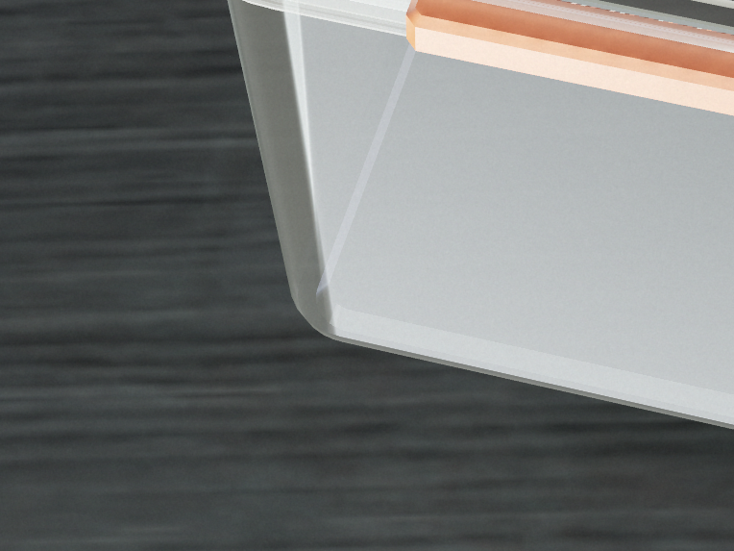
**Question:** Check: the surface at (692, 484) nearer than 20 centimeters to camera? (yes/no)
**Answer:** no

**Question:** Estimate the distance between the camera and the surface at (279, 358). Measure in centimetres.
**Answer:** 41.4 centimeters

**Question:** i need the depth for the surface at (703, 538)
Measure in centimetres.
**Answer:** 39.4 centimeters

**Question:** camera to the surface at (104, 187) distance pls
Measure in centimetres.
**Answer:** 43.3 centimeters

